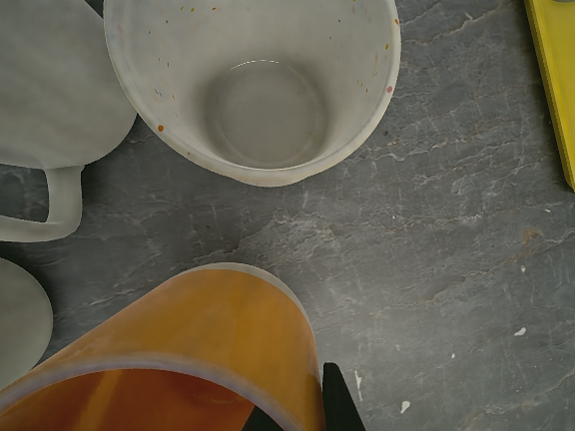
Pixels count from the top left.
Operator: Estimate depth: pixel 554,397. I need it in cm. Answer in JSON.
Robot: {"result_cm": 20.4}
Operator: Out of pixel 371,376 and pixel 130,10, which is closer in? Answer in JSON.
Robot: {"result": "pixel 130,10"}
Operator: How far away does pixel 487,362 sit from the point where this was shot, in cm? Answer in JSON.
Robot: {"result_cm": 19.9}
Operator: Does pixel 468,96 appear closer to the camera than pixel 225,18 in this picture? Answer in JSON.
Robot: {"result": false}
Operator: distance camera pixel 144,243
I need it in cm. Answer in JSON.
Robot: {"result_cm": 17.9}
